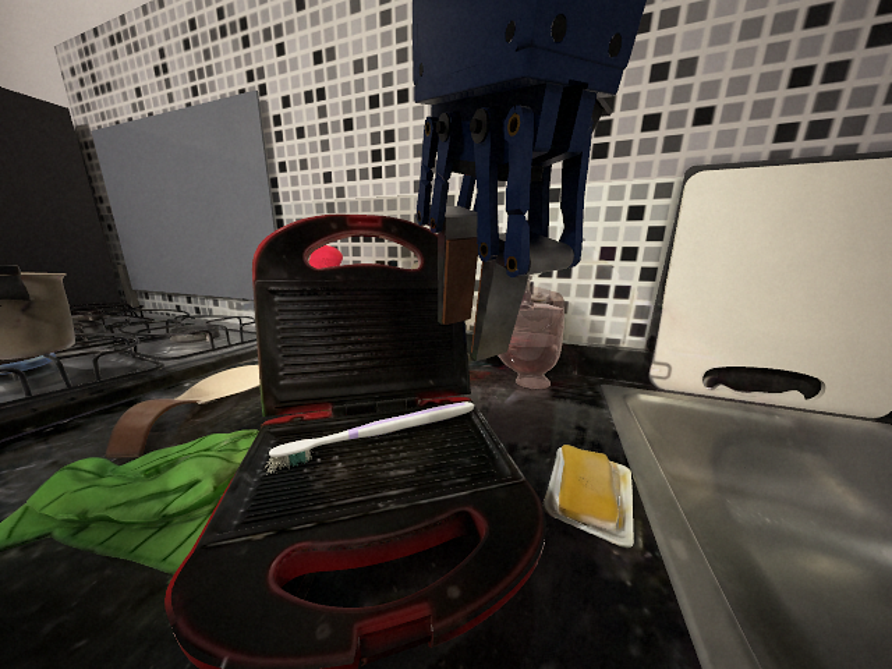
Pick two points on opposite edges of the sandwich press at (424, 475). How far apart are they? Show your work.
True size ~ 24.8 cm
Opposite edges: (258, 432), (543, 506)
Apparent size = sqrt((543 - 258)**2 + (506 - 432)**2) = 294 px
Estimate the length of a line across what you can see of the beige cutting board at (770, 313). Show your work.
True size ~ 33.6 cm
Opposite edges: (770, 166), (770, 403)
Apparent size = 403 - 166 = 237 px
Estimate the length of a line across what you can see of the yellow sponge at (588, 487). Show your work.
True size ~ 4.5 cm
Opposite edges: (560, 485), (614, 489)
Apparent size = sqrt((614 - 560)**2 + (489 - 485)**2) = 54 px
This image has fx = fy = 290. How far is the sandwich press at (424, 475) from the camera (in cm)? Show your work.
Depth = focal length * true size / apparent size = 290 * 24.8 / 294 = 24.5 cm
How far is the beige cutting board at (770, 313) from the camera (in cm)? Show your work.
Depth = focal length * true size / apparent size = 290 * 33.6 / 237 = 41.1 cm
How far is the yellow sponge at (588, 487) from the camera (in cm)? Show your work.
Depth = focal length * true size / apparent size = 290 * 4.5 / 54 = 24.2 cm
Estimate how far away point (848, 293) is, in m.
0.383
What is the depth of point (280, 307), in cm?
28.9
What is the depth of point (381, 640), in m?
0.132
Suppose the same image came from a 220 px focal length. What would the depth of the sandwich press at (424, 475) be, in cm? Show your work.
Depth = focal length * true size / apparent size = 220 * 24.8 / 294 = 18.6 cm
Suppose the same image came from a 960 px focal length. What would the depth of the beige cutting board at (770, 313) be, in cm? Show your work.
Depth = focal length * true size / apparent size = 960 * 33.6 / 237 = 136.1 cm
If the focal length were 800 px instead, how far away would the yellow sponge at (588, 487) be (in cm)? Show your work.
Depth = focal length * true size / apparent size = 800 * 4.5 / 54 = 66.7 cm
